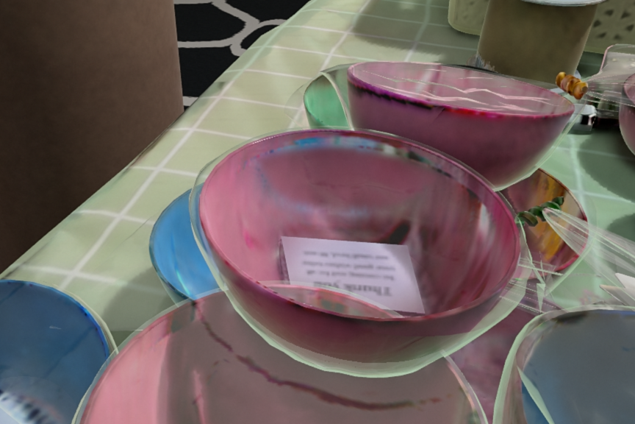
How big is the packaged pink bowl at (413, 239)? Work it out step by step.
True size ≈ 7.8 cm
Edge pixels: (189, 214), (527, 280)
Size in the image = √((527 - 189)² + (280 - 214)²) = 344 px
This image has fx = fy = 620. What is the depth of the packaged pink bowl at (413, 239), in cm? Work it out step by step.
Depth = focal length · true size / size in the image = 620 · 7.8 / 344 = 14.1 cm
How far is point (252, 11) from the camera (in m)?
1.584
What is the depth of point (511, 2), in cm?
35.6
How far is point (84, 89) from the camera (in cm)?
38.3
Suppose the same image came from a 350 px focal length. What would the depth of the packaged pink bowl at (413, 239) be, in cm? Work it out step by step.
Depth = focal length · true size / size in the image = 350 · 7.8 / 344 = 7.9 cm
